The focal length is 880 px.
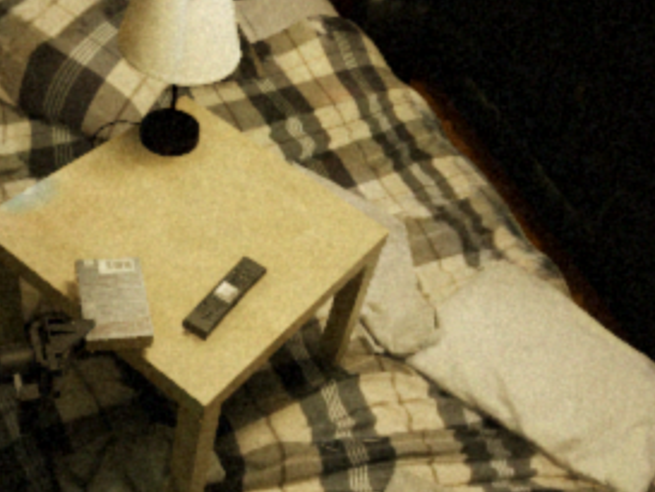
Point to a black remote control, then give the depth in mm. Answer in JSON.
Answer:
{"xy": [214, 301], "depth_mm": 1515}

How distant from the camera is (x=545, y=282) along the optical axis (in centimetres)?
223.3

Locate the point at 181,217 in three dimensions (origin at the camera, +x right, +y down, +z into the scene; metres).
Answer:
(-0.277, -0.055, 1.668)

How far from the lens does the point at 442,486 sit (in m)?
1.800

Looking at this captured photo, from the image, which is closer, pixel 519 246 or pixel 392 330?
pixel 392 330

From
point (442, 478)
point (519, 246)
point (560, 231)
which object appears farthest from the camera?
point (560, 231)

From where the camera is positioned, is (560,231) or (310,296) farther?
(560,231)

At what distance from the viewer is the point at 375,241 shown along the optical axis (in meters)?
1.723

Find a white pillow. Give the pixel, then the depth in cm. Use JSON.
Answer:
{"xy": [601, 409], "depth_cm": 196.8}

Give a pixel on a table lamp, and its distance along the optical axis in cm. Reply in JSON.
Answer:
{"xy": [154, 34], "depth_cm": 150.9}

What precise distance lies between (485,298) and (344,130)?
2.328 ft

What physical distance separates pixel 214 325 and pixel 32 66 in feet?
3.807

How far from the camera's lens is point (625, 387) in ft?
6.592

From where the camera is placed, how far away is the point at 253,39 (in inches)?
108.72

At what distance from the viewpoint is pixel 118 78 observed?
232.3 cm

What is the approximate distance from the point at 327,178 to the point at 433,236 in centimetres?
33.8

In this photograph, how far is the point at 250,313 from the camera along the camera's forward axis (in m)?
1.548

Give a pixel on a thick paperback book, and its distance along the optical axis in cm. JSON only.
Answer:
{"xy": [113, 294], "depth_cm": 145.7}

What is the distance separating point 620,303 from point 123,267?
1.821 metres

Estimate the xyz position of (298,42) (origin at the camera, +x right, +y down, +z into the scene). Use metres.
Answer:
(-0.088, -0.629, 2.692)

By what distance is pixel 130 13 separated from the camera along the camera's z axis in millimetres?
1535
